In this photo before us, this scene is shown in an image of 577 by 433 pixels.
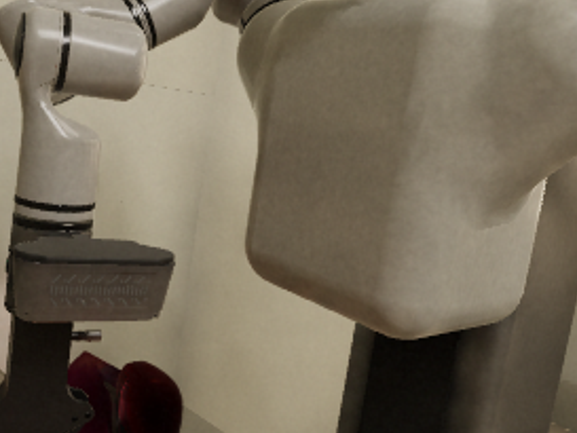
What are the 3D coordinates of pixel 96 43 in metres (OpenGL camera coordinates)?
(-0.128, 0.116, -0.383)

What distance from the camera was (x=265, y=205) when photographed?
0.549 meters

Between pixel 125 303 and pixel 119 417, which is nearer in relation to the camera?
pixel 125 303

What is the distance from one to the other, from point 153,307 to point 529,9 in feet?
1.005

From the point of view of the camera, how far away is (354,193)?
0.479m

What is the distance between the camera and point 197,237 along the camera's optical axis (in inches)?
56.89

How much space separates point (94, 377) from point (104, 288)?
2.825 ft

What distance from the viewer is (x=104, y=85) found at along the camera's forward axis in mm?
397

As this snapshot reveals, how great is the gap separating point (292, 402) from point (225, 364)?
0.393 m

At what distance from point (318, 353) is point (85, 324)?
0.932 m

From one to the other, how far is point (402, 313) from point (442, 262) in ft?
0.153

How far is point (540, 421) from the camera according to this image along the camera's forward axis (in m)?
0.693

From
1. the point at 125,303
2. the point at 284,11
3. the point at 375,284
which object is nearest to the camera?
the point at 125,303

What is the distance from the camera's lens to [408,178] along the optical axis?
449mm

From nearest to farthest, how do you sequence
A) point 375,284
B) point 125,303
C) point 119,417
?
point 125,303
point 375,284
point 119,417

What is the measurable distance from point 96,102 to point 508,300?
86.9 centimetres

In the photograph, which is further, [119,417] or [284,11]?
[119,417]

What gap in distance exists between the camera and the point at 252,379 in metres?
1.743

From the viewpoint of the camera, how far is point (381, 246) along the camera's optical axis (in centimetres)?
46.2

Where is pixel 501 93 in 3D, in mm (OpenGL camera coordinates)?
(137, 81, -417)

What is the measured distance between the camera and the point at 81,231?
0.410 metres

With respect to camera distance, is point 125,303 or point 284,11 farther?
point 284,11

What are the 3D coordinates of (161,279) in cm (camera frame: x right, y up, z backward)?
(-7.8, -3.9, -36.5)
